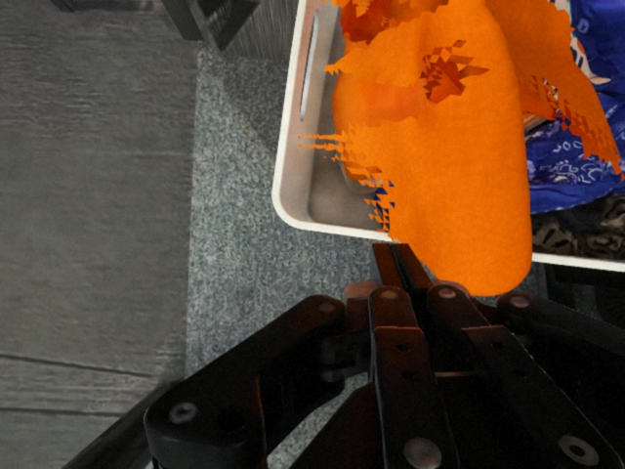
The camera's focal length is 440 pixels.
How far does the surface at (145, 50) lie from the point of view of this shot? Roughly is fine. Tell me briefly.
Looks like 117 centimeters.

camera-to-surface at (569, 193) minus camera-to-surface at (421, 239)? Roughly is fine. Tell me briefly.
The surface at (569, 193) is 6 centimeters farther back.

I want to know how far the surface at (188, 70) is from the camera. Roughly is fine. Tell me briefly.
117 centimeters, roughly.

